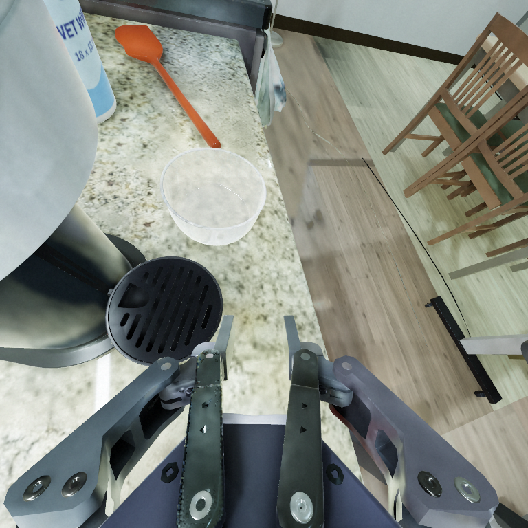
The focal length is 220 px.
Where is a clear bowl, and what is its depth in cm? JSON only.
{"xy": [214, 194], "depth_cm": 31.2}
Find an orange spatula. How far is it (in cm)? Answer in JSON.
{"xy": [138, 45], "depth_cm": 38.4}
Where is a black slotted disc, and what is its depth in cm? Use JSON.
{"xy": [156, 295], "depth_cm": 17.8}
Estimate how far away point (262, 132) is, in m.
0.390
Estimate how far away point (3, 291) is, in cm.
9.8
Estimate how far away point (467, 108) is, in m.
1.330
